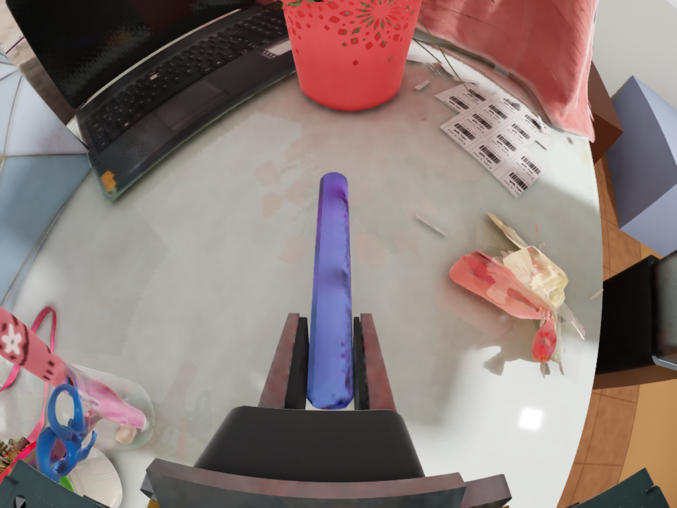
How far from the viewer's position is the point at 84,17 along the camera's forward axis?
23.8 cm

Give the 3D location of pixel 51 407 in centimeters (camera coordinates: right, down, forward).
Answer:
(-14.7, 7.9, 9.5)

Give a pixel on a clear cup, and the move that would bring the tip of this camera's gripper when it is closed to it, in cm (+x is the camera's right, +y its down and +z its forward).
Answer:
[114,394], offset (-14.9, 6.2, 3.8)

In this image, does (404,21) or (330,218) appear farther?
(404,21)

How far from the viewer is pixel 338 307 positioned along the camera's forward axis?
12.1 cm

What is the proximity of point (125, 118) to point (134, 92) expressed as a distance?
0.192 feet

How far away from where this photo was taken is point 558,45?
259mm

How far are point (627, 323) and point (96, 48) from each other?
0.824 m

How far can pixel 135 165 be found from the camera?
0.274 metres

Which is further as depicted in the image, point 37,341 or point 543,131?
point 543,131

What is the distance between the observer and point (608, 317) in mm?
298

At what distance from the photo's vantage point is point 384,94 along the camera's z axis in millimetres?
311

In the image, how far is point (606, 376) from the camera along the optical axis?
0.285m

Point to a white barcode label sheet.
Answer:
[512, 133]

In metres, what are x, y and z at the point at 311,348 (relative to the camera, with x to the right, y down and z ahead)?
(-0.010, 0.036, 0.113)

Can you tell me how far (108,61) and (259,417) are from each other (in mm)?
551

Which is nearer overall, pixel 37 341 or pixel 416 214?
pixel 37 341

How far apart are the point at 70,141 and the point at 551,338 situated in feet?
1.686

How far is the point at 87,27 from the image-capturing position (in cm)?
25.4

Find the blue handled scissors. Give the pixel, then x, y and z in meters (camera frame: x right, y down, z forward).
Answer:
(73, 454), at (-0.154, 0.116, 0.104)

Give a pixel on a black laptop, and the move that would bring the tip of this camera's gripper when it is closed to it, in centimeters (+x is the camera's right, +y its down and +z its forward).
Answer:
[178,86], offset (-20.6, -25.3, 20.9)
